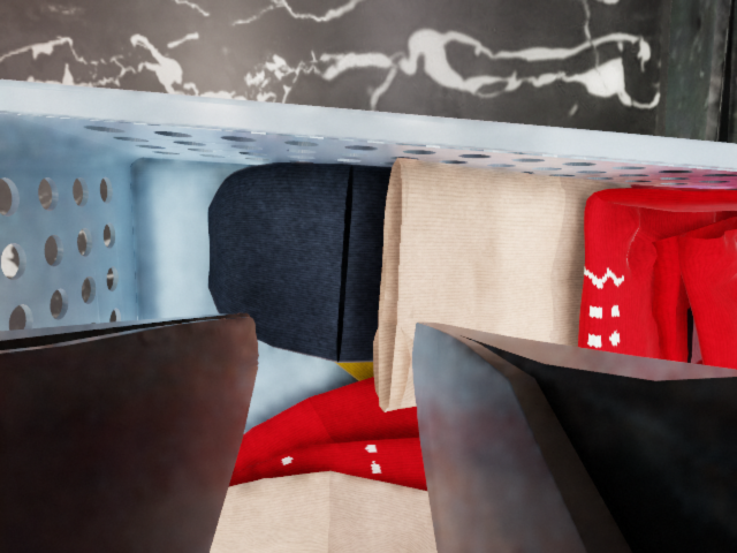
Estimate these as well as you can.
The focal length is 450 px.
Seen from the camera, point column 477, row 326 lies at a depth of 5.6 inches.
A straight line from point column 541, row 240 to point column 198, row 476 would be 4.8 inches long.
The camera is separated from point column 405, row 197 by 4.9 inches.
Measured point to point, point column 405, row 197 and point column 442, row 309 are 1.4 inches apart.
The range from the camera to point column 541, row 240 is 5.7 inches.
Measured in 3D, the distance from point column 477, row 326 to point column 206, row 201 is 4.4 inches.
